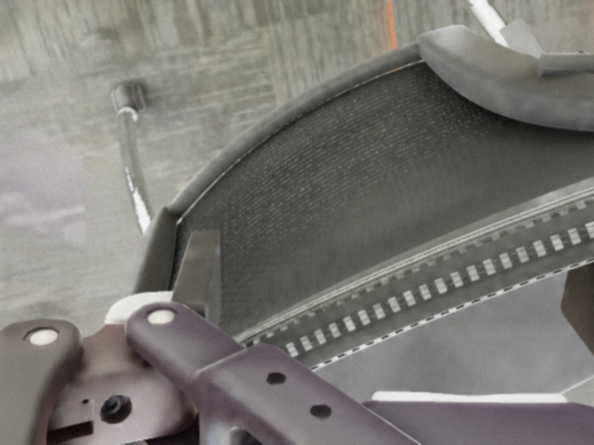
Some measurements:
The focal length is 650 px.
**Question:** How far does pixel (510, 165) lie from the point of view of this shot?
**Answer:** Around 14.2 inches.

**Question:** How far does pixel (106, 193) lie from the point of view of this shot?
**Answer:** Around 43.4 inches.

**Question:** How far does pixel (393, 344) lie from the point of view of this shot?
**Answer:** Around 26.7 inches.

**Question:** How far does pixel (178, 147) lie from the point of view of this shot?
**Answer:** Around 42.3 inches.

**Question:** How far does pixel (493, 286) lie from the point of view of this shot?
**Answer:** Around 4.8 inches.

**Question:** How far does pixel (88, 122) lie from the point of view of this shot?
**Answer:** Around 41.4 inches.

**Question:** Find the depth of pixel (261, 311).
**Answer:** Around 14.1 inches.

